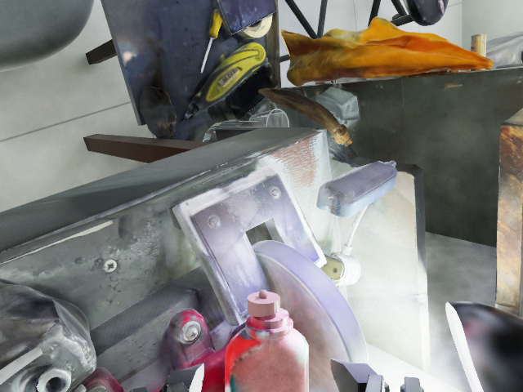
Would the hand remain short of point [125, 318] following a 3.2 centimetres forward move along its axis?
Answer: yes
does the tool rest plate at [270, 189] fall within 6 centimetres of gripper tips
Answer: no
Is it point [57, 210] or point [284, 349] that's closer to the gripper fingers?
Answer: point [284, 349]
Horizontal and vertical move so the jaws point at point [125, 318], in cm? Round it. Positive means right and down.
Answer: (-10, -2)
